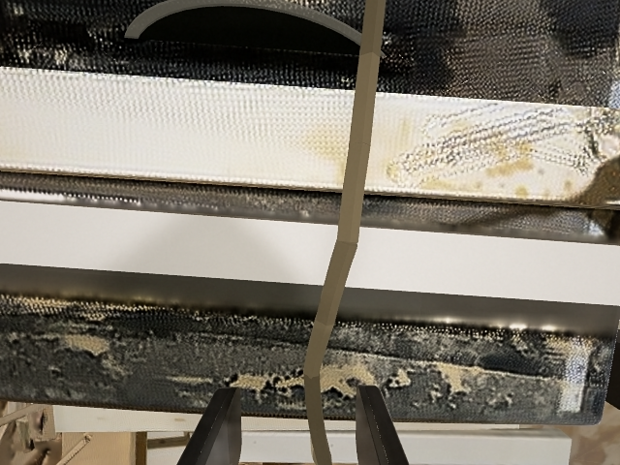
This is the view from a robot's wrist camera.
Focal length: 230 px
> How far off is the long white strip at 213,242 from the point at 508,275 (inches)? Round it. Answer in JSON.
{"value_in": 6}
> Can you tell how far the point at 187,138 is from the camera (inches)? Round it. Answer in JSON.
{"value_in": 5}
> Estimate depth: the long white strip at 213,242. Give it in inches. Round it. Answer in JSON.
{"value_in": 4}
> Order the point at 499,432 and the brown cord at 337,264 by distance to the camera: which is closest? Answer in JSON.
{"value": "brown cord at 337,264"}
